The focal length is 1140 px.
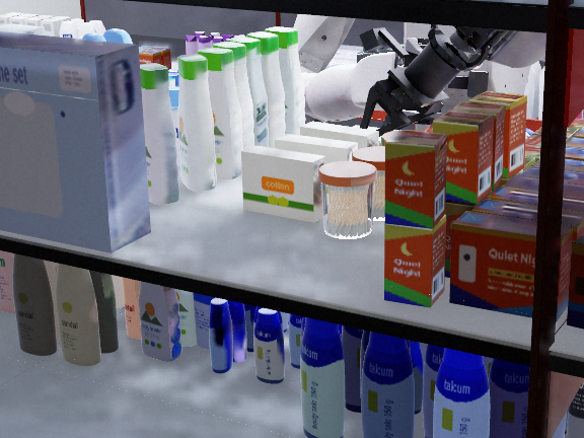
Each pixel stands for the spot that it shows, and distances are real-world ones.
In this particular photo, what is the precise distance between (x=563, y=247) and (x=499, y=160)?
0.175 metres

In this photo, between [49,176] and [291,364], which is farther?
[291,364]

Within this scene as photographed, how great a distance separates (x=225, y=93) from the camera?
1509mm

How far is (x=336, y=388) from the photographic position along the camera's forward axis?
1.481 meters

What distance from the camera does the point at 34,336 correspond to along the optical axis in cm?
177.8

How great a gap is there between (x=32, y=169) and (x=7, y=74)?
113 mm

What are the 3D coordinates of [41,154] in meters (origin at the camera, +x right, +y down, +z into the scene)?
(-0.288, -0.074, 1.305)

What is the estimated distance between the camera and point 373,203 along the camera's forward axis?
1.328 meters

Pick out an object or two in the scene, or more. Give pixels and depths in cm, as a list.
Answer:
- large pale blue box (75, 160): 128.1 cm

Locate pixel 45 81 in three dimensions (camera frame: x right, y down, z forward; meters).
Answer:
(-0.275, -0.153, 1.268)

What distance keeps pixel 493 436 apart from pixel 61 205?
1.993 feet

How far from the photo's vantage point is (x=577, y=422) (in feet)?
4.911

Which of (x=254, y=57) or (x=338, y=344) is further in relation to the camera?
(x=254, y=57)

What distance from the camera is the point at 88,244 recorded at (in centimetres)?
131.0

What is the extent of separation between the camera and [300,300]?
1.178 meters

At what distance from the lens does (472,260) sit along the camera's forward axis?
111.9cm

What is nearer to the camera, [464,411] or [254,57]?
[464,411]

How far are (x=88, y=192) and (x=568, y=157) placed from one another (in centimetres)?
55.2
